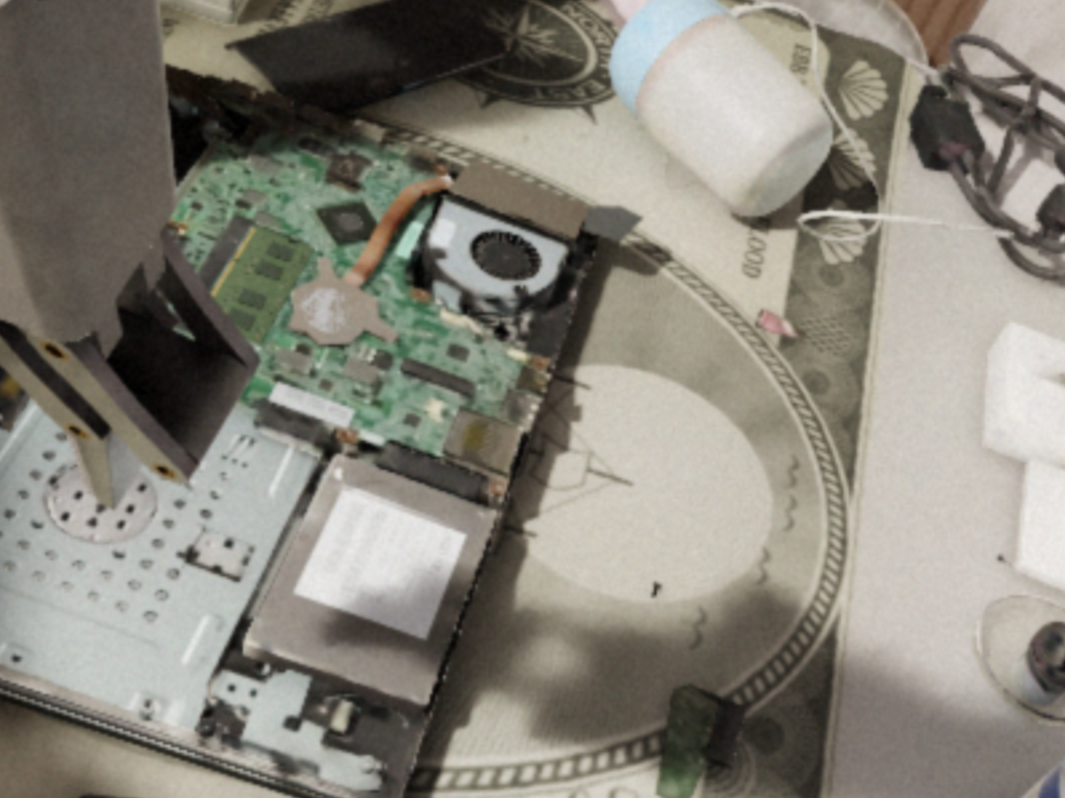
For a two-finger grasp, how wide is the hard drive at (383, 567)? Report lengths in millimetres. Leave out the unit.
70
how far away is the small white box at (1036, 380) from the camera in this shot
Report lengths in millimetres. Leave out the unit.
758
